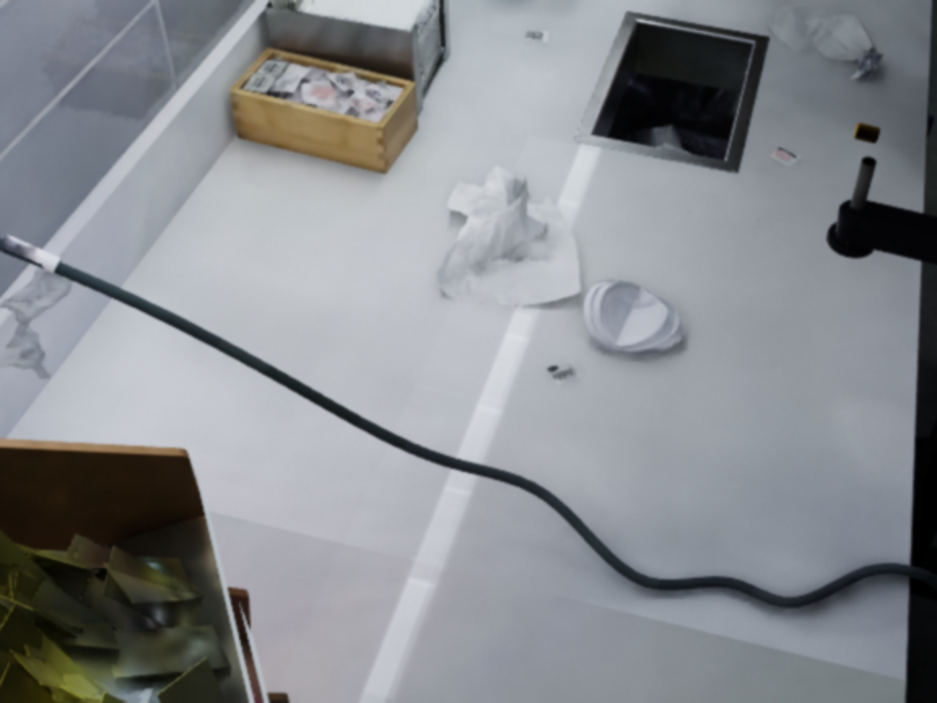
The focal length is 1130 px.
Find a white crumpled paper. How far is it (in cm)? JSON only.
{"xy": [817, 26], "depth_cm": 145.5}
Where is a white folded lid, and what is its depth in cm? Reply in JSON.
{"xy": [645, 316], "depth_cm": 106.8}
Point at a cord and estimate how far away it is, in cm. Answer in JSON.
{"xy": [583, 532], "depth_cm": 87.8}
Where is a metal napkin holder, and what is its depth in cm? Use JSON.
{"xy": [363, 51], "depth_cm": 123.6}
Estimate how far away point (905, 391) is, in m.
1.046
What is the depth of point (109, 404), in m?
0.984
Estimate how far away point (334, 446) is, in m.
0.966
